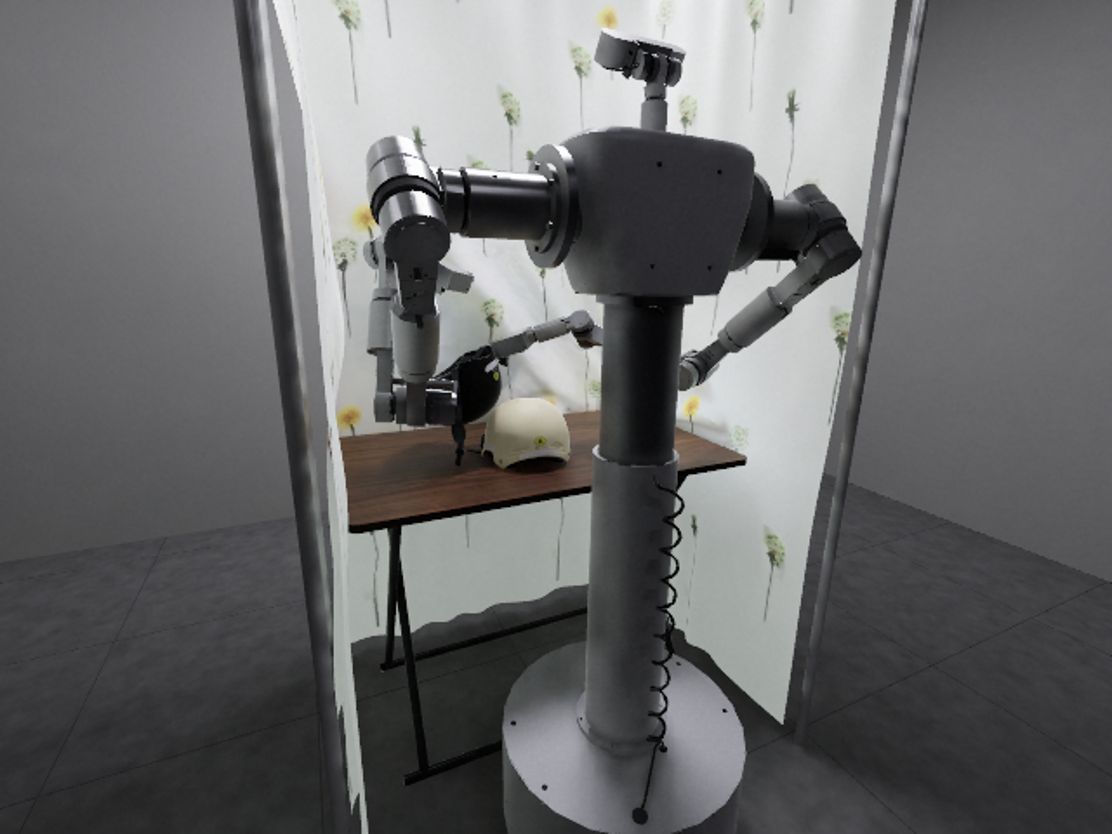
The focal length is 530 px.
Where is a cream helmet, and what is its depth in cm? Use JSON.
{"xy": [516, 438], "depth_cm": 125.9}
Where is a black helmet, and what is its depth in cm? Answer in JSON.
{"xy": [475, 395], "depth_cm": 125.6}
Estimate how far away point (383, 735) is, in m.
1.415
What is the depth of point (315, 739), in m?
1.401
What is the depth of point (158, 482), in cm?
239.1
